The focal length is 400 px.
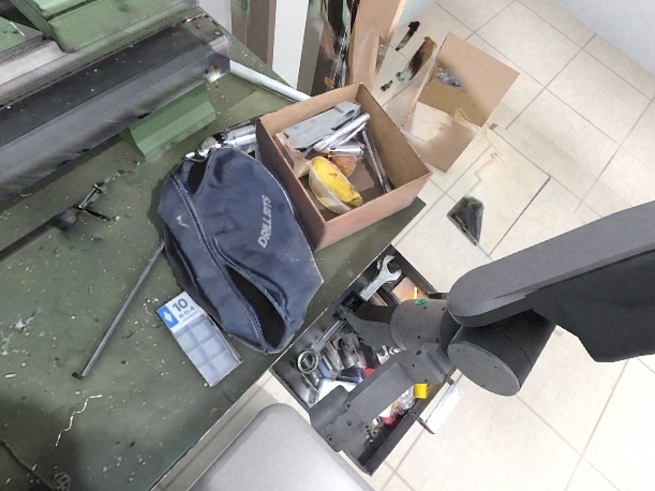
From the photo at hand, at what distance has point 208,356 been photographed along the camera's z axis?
40.3 centimetres

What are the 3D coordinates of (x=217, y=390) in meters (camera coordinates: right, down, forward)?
(-0.111, 0.147, 0.402)

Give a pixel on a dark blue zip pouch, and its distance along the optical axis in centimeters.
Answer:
(226, 238), 42.2 centimeters

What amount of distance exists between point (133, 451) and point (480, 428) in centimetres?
112.6

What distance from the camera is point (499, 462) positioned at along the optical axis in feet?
3.873

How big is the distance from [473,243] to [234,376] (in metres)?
1.240

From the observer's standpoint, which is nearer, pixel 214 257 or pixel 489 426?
pixel 214 257

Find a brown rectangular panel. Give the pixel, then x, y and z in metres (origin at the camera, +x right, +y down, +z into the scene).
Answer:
(449, 119), at (0.420, -0.433, 1.349)

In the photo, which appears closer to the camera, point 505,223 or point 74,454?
point 74,454

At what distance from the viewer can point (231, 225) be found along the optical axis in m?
0.432

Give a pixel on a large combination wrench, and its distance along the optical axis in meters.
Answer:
(317, 347), 0.528 meters

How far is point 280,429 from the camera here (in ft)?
2.900

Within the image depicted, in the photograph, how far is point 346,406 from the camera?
359mm

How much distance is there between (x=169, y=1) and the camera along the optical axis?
0.354m

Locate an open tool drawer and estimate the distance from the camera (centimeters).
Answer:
(374, 442), 55.0 centimeters

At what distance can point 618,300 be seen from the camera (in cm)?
24.3

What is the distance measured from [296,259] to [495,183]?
4.538 feet

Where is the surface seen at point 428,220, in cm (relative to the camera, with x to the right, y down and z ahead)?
(37.6, -9.5, 146.7)

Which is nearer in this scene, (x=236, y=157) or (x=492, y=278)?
(x=492, y=278)

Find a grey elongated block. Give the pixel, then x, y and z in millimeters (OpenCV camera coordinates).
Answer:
[337,114], at (12, -165, 495)

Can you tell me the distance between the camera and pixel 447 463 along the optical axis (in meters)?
1.154

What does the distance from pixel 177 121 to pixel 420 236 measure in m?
1.089

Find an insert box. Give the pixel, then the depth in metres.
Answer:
(206, 356), 0.402 metres
